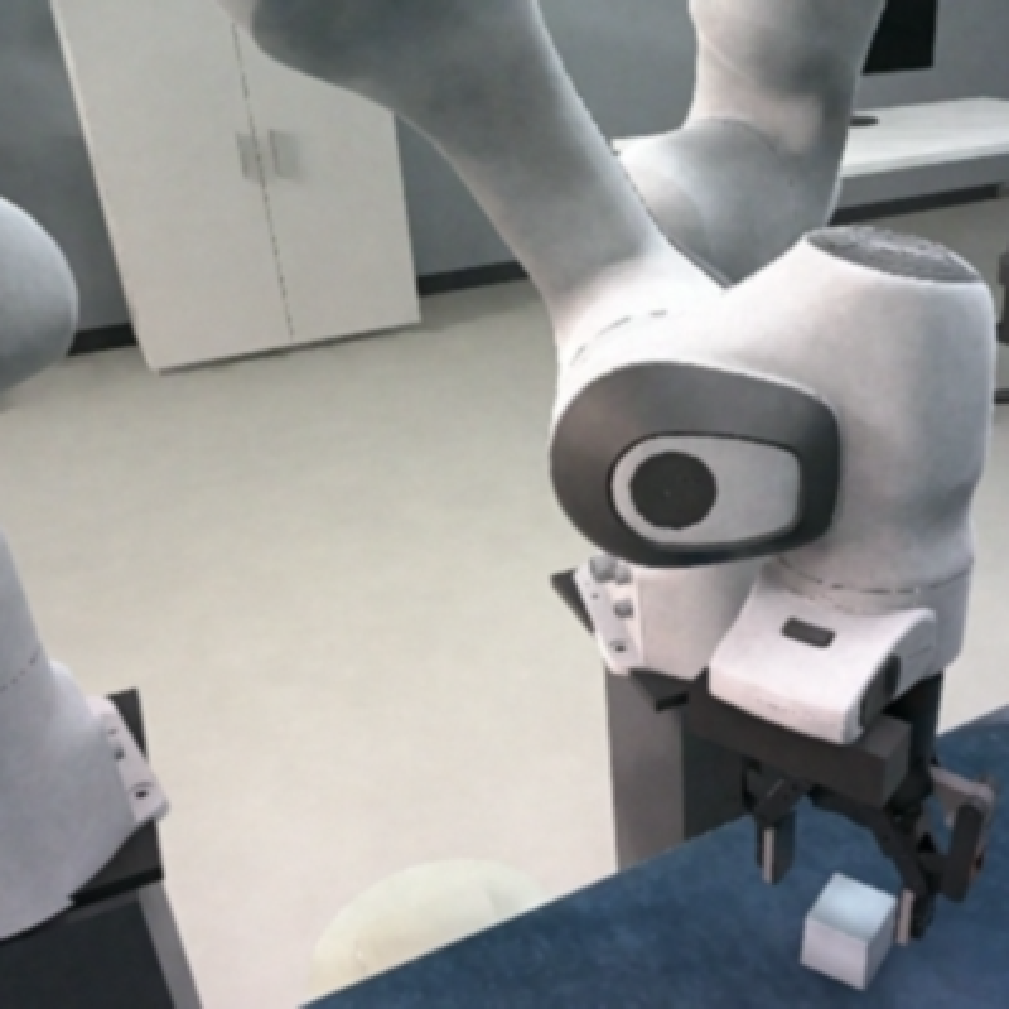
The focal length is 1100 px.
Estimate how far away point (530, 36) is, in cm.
42.9
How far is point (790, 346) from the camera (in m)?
0.41
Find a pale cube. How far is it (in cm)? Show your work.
Pixel: (843, 919)
Endpoints: (828, 976), (869, 885)
Apparent size = √((869 − 828)² + (976 − 885)²) = 100 px
True size ≈ 5.1 cm
Distance from the camera = focal length × true size ÷ apparent size = 1100 × 5.1 ÷ 100 = 56.1 cm
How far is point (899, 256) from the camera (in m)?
0.40
